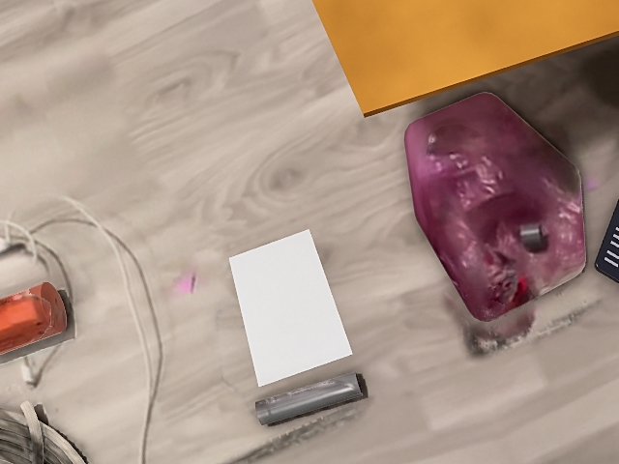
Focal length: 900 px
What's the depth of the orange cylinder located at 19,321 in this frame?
It's 937 mm away.
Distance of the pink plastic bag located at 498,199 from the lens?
Looks like 911 mm.
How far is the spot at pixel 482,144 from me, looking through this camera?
Approximately 927 mm.
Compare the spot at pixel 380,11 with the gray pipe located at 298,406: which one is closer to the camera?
I'd say the spot at pixel 380,11.
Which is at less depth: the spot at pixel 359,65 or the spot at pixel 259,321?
Pretty sure it's the spot at pixel 359,65.
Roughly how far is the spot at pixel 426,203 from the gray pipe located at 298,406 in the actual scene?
That's roughly 244 mm.
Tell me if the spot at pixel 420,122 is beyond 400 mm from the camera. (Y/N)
Y
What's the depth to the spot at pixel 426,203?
The camera is 929 mm from the spot at pixel 426,203.
